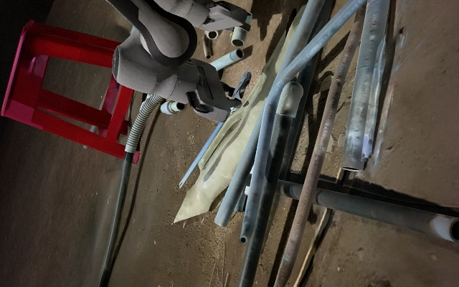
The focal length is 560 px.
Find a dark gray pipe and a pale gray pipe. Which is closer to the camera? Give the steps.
Dark gray pipe: pixel (417, 222), depth: about 71.3 cm
Pale gray pipe: pixel (369, 53), depth: about 91.7 cm
Compare the depths: 71.3 < 91.7
Closer to the camera: dark gray pipe
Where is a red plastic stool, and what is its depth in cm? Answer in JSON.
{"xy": [24, 102], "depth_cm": 188.5}
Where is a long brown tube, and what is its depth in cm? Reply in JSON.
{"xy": [316, 169], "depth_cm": 92.9}
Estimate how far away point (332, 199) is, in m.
0.897
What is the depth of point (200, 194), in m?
1.439
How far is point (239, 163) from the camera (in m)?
1.185
